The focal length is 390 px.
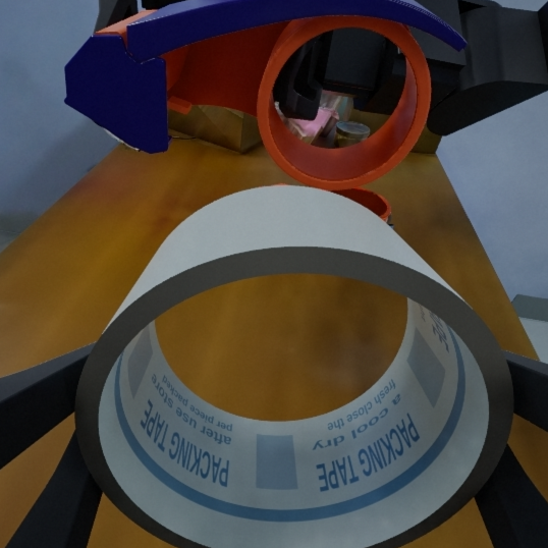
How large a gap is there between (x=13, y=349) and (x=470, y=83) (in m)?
0.498

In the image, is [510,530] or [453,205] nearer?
[510,530]

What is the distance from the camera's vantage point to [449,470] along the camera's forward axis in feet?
0.284

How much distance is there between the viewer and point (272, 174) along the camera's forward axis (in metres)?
0.619

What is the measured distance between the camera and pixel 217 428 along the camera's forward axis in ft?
0.400

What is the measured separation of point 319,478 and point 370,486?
0.61 inches

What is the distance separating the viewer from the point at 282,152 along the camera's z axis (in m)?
0.188

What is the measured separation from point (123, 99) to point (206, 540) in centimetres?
16.1

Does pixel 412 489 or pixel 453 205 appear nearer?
pixel 412 489

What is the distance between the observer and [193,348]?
33.7cm

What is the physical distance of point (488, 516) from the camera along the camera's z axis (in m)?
0.083

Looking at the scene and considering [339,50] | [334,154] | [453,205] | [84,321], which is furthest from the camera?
[453,205]

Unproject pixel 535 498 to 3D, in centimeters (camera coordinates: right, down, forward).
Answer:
(5.3, 4.6, 8.0)

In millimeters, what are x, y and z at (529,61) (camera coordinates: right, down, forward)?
(257, -214, 418)

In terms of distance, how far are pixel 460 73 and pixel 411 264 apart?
0.444 m

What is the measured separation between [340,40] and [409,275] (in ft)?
1.278

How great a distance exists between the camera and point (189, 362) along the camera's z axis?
12.82 inches

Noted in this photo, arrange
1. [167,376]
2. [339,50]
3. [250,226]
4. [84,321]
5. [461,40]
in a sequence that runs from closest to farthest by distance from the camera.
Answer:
1. [250,226]
2. [167,376]
3. [461,40]
4. [84,321]
5. [339,50]

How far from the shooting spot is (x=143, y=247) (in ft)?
1.440

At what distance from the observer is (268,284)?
1.364 ft

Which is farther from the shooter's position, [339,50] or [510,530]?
[339,50]

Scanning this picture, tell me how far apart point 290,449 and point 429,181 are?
24.96 inches

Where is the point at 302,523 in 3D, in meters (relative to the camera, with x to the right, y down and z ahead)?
(0.007, 0.066, 0.100)
